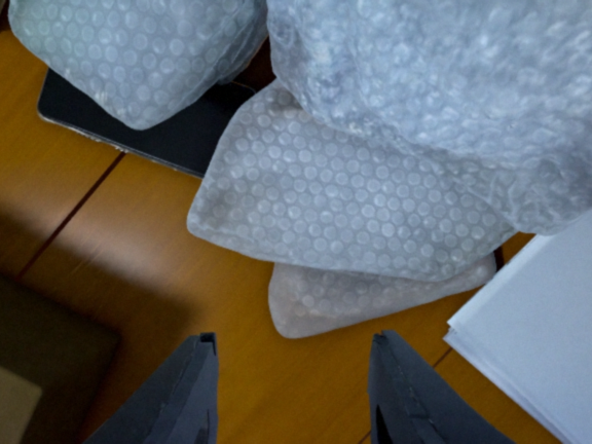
Determine whether the spot at pixel (317, 110) is positioned farther from the camera than the spot at pixel (56, 272). (Y/N) N
Can you see whether the spot at pixel (307, 333) or the spot at pixel (519, 221) is farther from the camera? the spot at pixel (307, 333)
distance from camera to the spot at pixel (90, 386)? Use centimetres. Round it. Don't use digits. thirty-nine centimetres
So how far away from us is the spot at pixel (372, 38) in this picture? Use centimetres. Round it. Don't use digits. twenty-six centimetres
How far away from the viewer does the spot at pixel (552, 98) sit? Use centimetres. Round it. Don't use digits. twenty-four centimetres
In the actual world, the spot at pixel (519, 221) is how far from the spot at pixel (90, 386)? Use centimetres. Round it. Don't use digits. thirty-three centimetres
